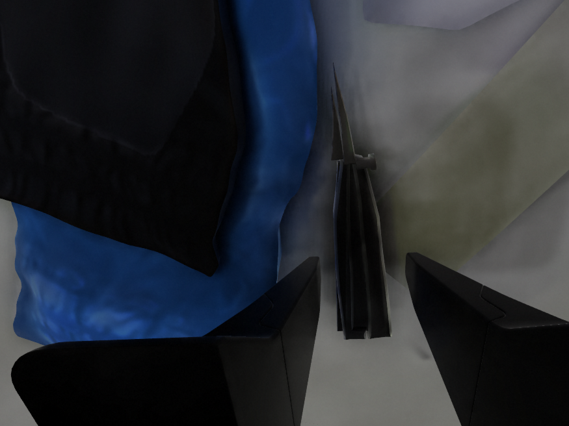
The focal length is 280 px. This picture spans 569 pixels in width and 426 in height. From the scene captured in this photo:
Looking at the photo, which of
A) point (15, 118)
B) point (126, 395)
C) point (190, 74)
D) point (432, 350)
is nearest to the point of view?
point (126, 395)

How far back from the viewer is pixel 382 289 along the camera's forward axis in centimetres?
10.7

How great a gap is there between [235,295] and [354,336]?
5.5 centimetres

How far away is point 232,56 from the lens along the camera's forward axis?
93 mm

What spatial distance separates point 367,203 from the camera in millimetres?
99

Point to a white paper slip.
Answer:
[534,100]

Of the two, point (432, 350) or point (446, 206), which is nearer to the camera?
point (432, 350)

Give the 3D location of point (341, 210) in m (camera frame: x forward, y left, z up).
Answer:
(0.101, -0.023, 0.001)

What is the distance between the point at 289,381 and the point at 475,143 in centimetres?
10.8

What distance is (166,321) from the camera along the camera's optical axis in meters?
0.13

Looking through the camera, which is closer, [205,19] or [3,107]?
[205,19]

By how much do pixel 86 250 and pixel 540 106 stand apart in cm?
19.0

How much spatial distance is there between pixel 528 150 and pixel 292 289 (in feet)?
0.36

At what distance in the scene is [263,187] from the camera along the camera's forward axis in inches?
4.36

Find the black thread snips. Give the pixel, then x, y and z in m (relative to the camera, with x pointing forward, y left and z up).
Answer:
(361,254), at (0.105, -0.032, -0.017)

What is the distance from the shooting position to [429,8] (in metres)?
0.09

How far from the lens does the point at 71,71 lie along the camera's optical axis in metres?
0.11

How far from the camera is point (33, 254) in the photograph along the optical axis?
0.13 m

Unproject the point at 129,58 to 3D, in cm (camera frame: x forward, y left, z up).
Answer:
(10.7, 5.0, 5.2)
